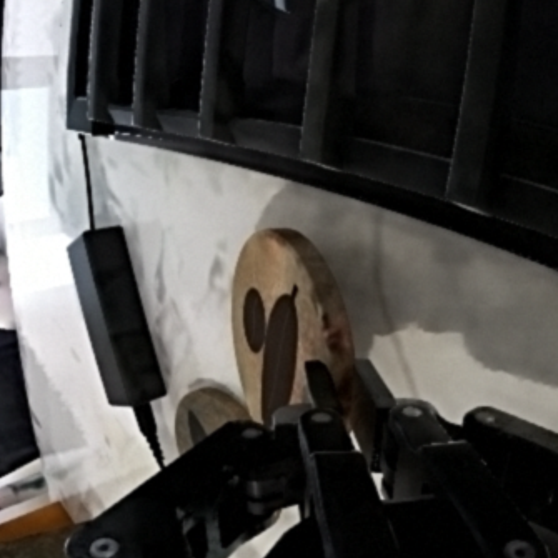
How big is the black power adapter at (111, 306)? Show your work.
Actual size ≈ 12.4 cm
Opposite edges: (91, 229), (138, 404)
Apparent size = √((138 - 91)² + (404 - 229)²) = 181 px
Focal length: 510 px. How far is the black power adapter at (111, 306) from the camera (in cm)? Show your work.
Distance = focal length × actual size / apparent size = 510 × 12.4 / 181 = 34.9 cm
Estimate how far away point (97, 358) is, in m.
0.362
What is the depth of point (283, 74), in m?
0.226
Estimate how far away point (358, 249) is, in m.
0.199
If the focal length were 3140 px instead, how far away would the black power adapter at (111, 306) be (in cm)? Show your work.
Distance = focal length × actual size / apparent size = 3140 × 12.4 / 181 = 215.1 cm
